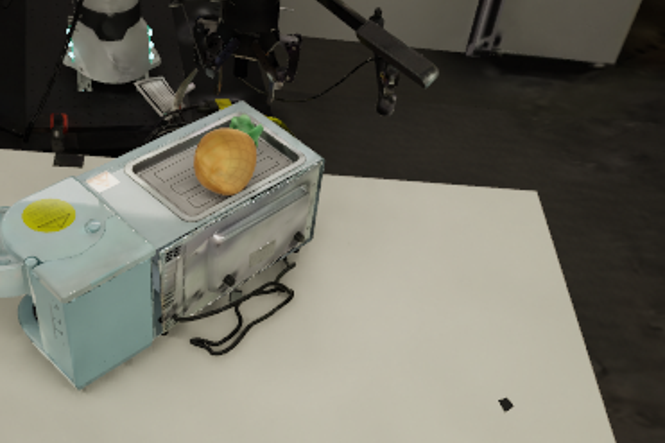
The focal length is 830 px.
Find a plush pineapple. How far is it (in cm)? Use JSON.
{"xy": [221, 160], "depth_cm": 110.4}
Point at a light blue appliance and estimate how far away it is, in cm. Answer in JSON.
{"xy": [79, 264], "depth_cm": 102.2}
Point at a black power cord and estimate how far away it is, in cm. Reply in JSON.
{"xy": [203, 343], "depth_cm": 123.0}
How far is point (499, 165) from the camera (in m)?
2.904
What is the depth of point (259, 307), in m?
1.298
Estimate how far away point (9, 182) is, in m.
1.389
